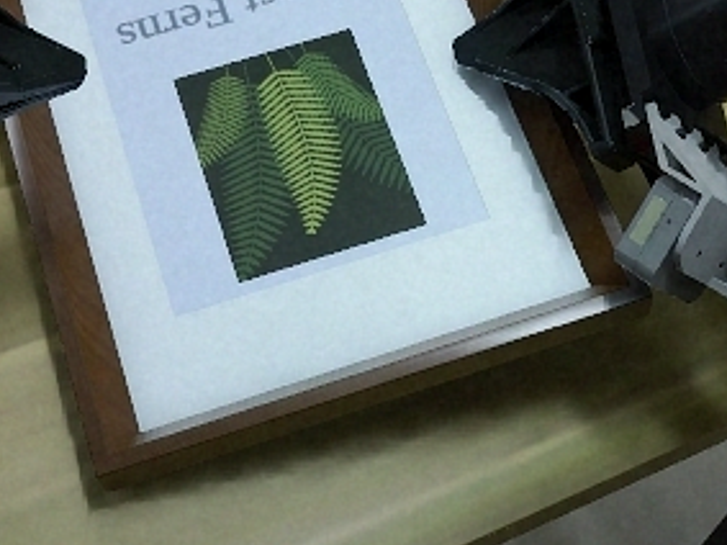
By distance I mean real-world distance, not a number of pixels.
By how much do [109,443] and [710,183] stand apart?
0.859 feet

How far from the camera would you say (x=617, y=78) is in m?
0.632

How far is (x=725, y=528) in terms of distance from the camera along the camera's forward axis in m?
1.262

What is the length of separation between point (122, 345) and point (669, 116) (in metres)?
0.250

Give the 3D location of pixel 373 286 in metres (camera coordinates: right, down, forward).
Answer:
(0.005, 0.006, 0.656)

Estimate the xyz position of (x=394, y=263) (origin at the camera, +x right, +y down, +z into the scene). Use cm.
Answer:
(1.4, -0.4, 66.1)

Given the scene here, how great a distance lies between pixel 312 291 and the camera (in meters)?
0.658

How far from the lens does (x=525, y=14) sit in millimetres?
679

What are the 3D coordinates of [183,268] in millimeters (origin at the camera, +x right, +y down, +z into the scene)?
(-78, -1, 669)

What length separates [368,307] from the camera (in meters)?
0.651

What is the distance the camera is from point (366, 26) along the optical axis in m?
0.725

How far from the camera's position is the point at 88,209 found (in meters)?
0.688

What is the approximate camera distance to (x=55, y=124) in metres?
0.709

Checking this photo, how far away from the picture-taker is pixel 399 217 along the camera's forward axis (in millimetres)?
672

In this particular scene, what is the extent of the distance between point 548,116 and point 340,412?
0.164m
